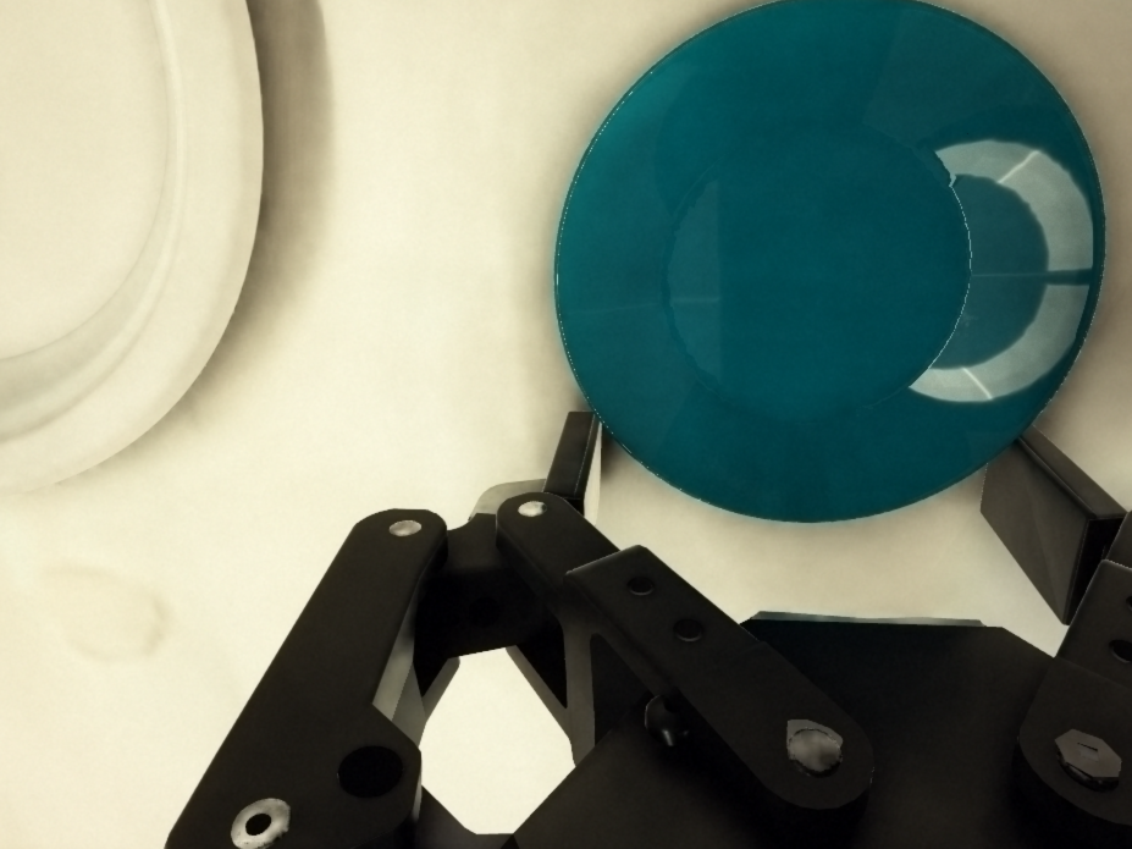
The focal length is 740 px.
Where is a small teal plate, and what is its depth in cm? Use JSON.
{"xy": [915, 240], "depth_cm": 14.0}
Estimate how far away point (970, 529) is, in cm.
16.5
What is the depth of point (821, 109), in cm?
13.2
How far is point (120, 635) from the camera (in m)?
0.194
